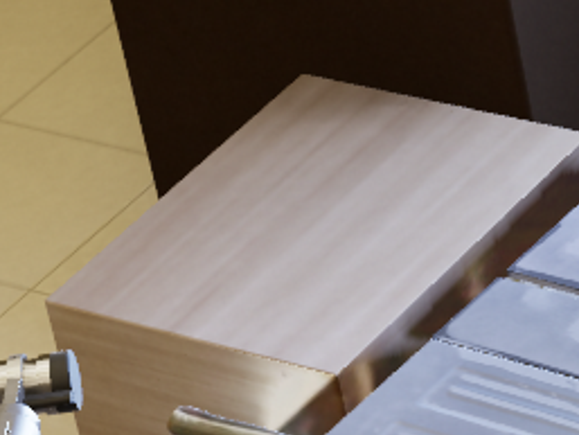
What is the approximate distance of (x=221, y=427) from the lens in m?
4.549

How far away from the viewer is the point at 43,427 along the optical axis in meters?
6.200

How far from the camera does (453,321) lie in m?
4.666

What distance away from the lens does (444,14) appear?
235.47 inches

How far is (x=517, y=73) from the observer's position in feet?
19.564

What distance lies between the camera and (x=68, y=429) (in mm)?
6186

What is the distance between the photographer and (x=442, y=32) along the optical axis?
19.687 ft

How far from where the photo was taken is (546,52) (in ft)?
19.673

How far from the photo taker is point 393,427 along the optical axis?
14.889ft
